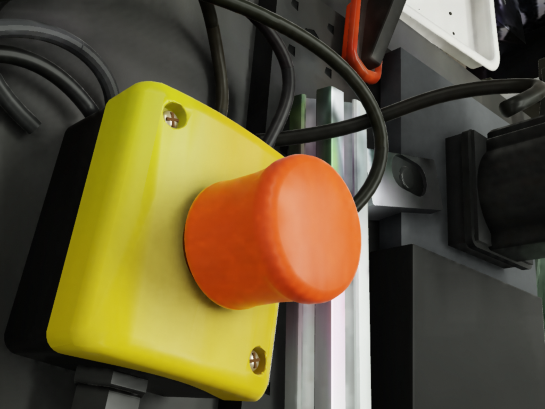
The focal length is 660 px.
When you look at this picture and think about how far things are from the camera, which would you say is nearer, the point at (204, 139) or the yellow emergency stop box at (269, 235)?
=> yellow emergency stop box at (269, 235)
When you look at this picture and think about how far things are from the camera, which would you say is nearer, the point at (117, 381) or the point at (133, 27)?
=> point at (117, 381)
When you look at this picture and think about how far things are from the camera, which would you say is nearer, the point at (71, 109) or the point at (424, 402)?
=> point at (71, 109)
Looking at this photo, what's the depth of the point at (441, 294) (meters)?
=> 0.310
How far from the camera would you say the point at (325, 94) is (meters)?
=> 0.285
Next, the distance between the point at (117, 381) and the yellow emergency stop box at (269, 235). Measure in meters.
=> 0.076
